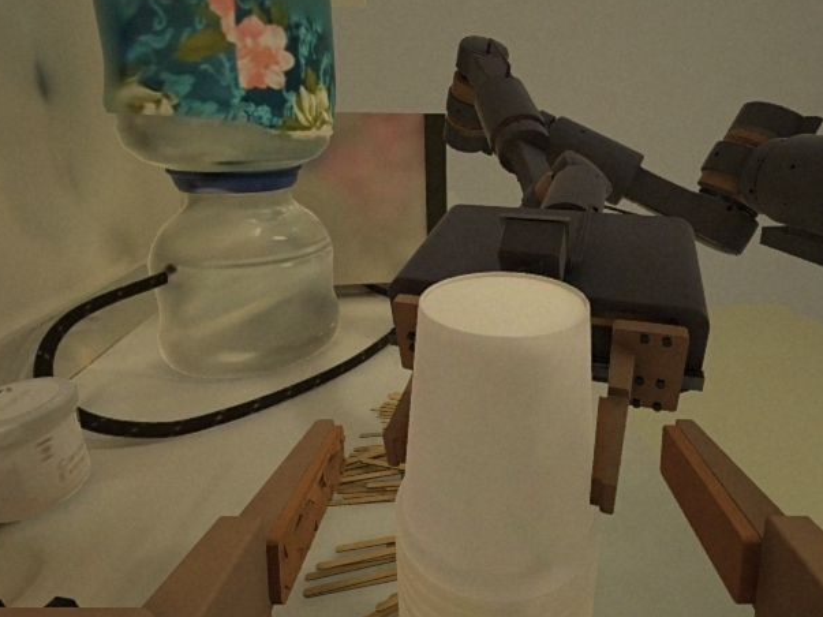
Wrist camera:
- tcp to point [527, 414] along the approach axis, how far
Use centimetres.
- Estimated 1.2 centimeters.
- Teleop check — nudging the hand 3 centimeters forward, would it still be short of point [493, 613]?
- no
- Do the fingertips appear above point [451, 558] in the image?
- Yes.
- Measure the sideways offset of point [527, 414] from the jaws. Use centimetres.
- Estimate: 0.6 centimeters right.
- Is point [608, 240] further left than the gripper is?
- no
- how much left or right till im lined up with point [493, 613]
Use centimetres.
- 0.2 centimeters left.
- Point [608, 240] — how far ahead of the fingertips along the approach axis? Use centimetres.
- Roughly 13.5 centimeters ahead of the tips.
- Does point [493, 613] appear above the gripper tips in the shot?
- No.
